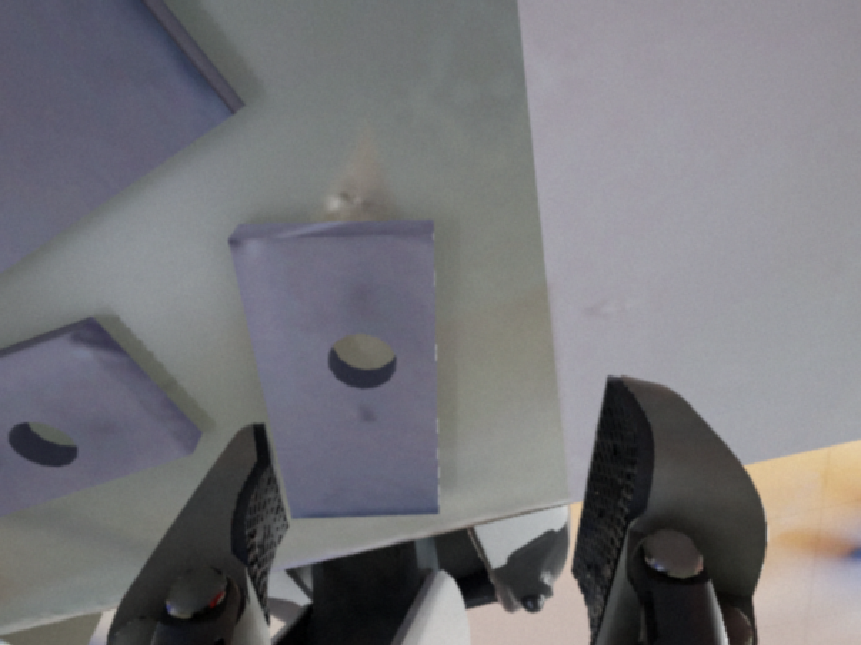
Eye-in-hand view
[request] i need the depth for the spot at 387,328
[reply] 0.144 metres.
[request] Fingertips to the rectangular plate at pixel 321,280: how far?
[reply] 0.044 metres.
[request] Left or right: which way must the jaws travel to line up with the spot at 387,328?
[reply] Left.
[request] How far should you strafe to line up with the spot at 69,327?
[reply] Left by 0.098 metres.
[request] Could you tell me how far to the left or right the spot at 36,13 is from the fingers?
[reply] Left by 0.071 metres.
